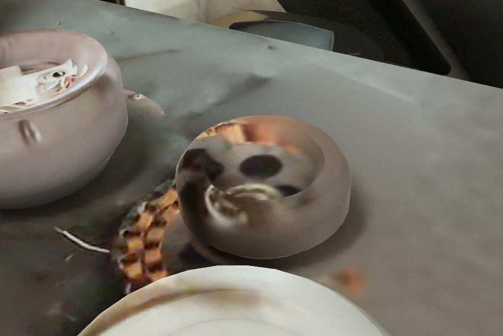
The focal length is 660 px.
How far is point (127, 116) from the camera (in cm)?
51.1
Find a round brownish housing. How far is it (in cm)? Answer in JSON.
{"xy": [28, 138], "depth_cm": 43.0}
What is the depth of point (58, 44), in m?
0.524
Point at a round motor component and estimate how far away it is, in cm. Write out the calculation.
Pixel: (243, 208)
Edge pixels: (176, 187), (350, 187)
Size in the image = 350 - 176 = 174 px
True size ~ 11.0 cm
Depth = focal length * true size / size in the image = 660 * 11.0 / 174 = 41.7 cm
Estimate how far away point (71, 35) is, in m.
0.528
